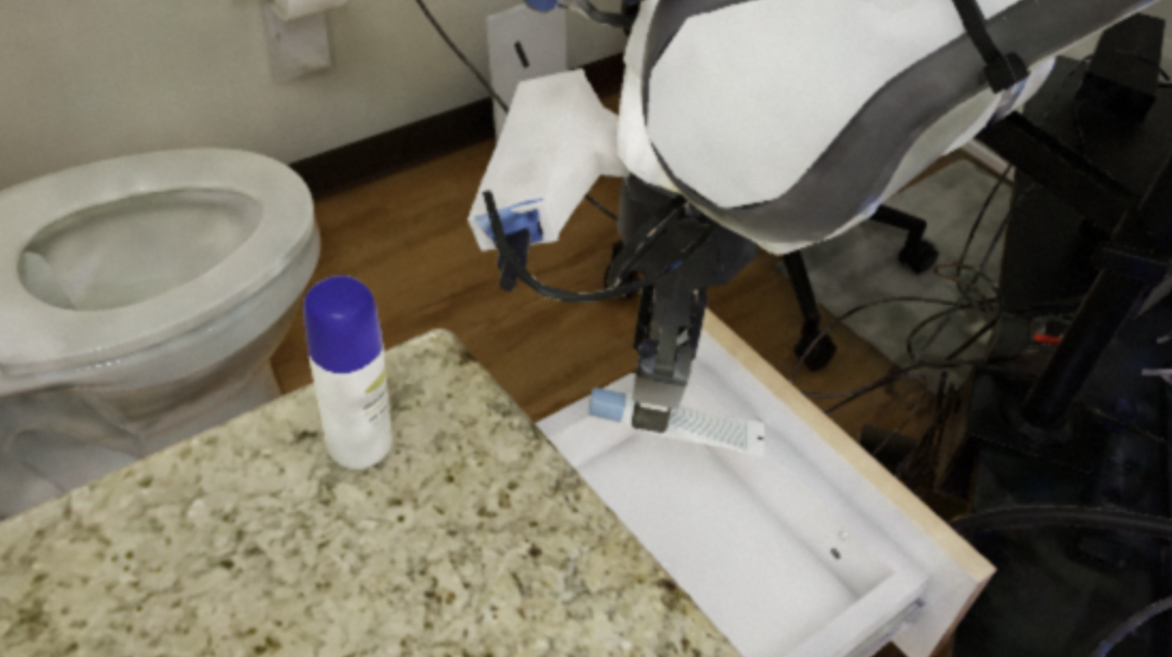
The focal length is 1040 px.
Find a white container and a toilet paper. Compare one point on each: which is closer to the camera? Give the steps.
White container: at (346, 402), depth ≈ 55.0 cm
Toilet paper: at (308, 47), depth ≈ 178.0 cm
Depths: 55.0 < 178.0
Closer to the camera: white container
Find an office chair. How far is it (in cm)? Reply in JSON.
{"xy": [914, 246], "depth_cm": 202.7}
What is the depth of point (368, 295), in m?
0.52
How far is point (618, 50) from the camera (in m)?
2.29
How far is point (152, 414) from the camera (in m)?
1.31
